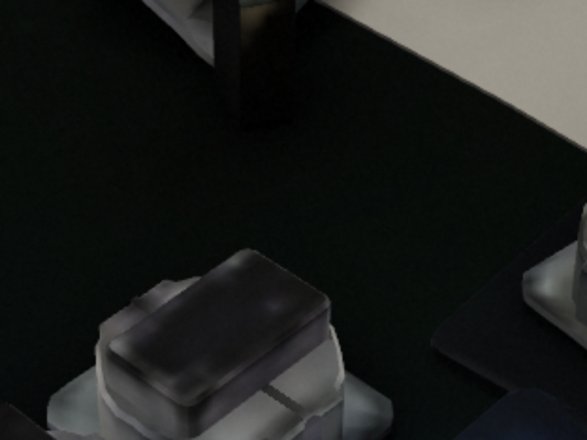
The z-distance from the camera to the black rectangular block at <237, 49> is 485 mm.
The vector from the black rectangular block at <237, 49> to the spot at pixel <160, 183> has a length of 32 mm.
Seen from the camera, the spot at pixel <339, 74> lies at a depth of 515 mm.
